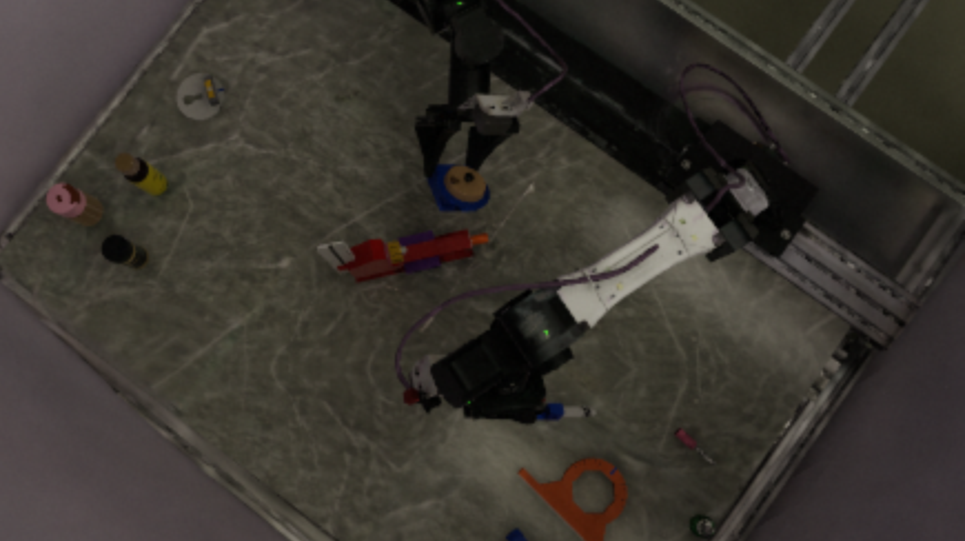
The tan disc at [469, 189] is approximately 0.3 feet in width.
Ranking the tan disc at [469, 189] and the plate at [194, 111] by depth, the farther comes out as the plate.
